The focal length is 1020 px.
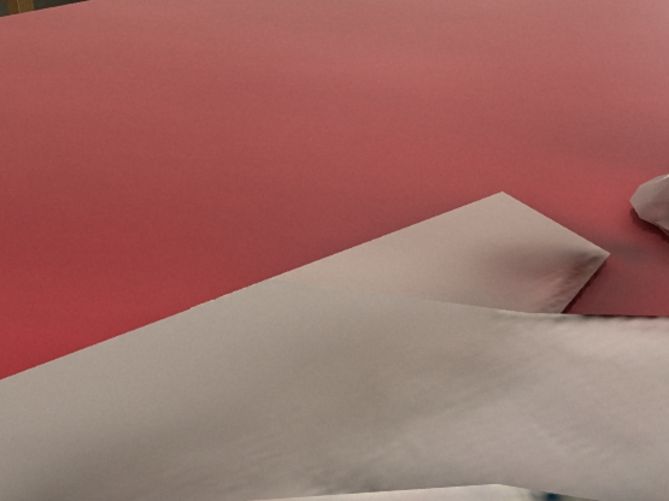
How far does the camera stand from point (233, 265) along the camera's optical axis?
0.329 m

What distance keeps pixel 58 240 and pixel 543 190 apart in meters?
0.177

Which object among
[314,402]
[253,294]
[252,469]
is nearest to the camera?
[252,469]

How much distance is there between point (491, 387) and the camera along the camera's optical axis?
0.721 feet

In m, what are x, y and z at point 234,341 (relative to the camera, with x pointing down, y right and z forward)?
(0.022, -0.024, 0.249)

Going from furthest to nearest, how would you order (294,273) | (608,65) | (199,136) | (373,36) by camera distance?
(373,36)
(608,65)
(199,136)
(294,273)

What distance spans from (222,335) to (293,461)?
59 millimetres

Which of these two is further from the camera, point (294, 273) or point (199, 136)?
point (199, 136)

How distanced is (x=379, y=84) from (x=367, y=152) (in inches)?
4.82

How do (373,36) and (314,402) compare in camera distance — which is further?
(373,36)

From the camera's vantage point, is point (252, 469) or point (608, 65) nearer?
point (252, 469)

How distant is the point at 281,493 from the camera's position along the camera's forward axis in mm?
191

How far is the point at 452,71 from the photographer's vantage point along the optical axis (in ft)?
1.874

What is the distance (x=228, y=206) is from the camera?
381mm

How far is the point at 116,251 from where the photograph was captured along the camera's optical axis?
1.130 feet

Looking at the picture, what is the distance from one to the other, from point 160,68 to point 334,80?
11.5cm

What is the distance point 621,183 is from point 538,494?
238 millimetres

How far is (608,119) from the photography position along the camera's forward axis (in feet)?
1.536

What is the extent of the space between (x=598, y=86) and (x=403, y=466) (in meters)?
0.375

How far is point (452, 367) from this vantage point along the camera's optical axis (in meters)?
0.228

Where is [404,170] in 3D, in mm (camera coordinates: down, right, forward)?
(-32, 28, 412)

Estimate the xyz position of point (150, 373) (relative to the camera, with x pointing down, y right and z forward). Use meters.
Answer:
(0.029, -0.043, 0.237)

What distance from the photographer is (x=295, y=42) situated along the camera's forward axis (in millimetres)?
667
